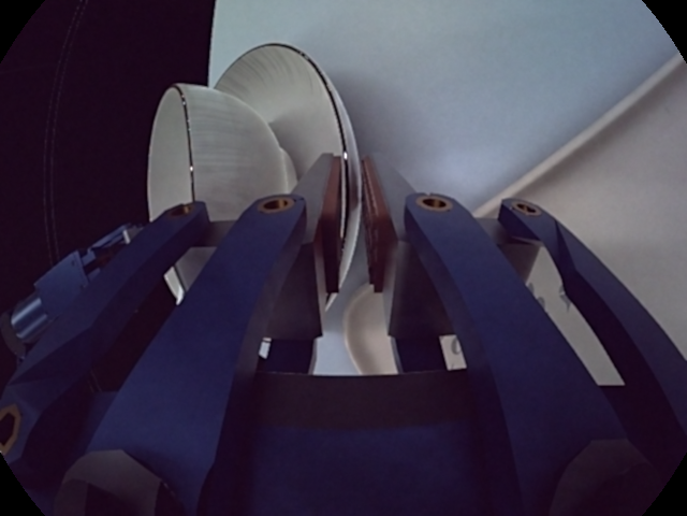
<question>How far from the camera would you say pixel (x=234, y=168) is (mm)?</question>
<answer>approximately 88 mm</answer>
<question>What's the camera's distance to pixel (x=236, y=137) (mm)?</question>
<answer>approximately 89 mm</answer>
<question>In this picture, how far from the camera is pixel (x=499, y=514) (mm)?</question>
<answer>approximately 10 mm</answer>
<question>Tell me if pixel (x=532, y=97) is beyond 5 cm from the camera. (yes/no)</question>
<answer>yes</answer>
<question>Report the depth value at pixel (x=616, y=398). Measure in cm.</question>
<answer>approximately 1.5 cm</answer>
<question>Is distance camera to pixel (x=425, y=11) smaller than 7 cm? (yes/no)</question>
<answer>no</answer>
